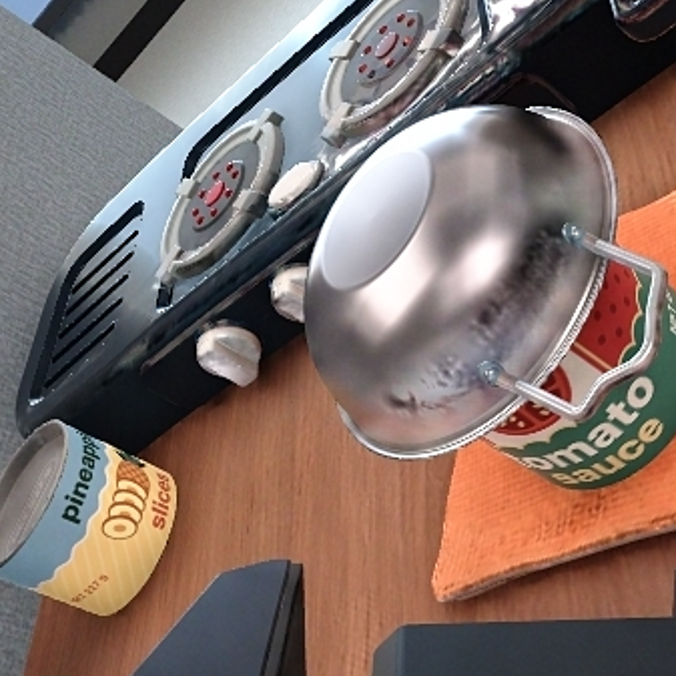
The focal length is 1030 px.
Determine, in the wrist camera frame, whether the TCP must shift up or down to point straight at the silver metal pan near (402, 333).
[A] up
[B] down
-> A
So how far away from us is the orange cloth near (478, 542) in this picture?
[A] 293 millimetres
[B] 491 millimetres
[C] 822 millimetres
[D] 175 millimetres
-> A
Distance from the jaw tips to the silver metal pan near (402, 333) along the approach axis?
[A] 211 millimetres
[B] 81 millimetres
[C] 339 millimetres
[D] 131 millimetres
-> B
how far sideways is the silver metal pan near (402, 333) from the tool tip
[mm]
-> left: 15 millimetres
Question for the scene: gripper goes 500 millimetres ahead in its facing direction — is the point at (185, 293) still beyond it?
[A] No
[B] Yes
-> A
